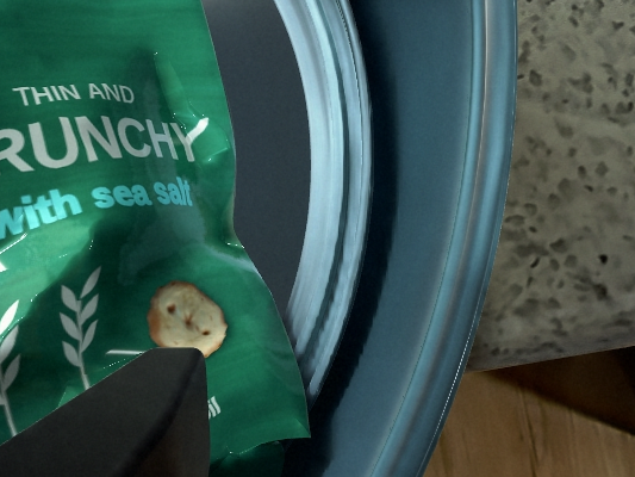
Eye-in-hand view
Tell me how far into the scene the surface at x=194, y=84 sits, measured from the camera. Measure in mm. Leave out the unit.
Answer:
205
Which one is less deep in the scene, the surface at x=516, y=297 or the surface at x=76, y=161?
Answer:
surface at x=76, y=161
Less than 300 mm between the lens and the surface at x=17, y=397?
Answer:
yep
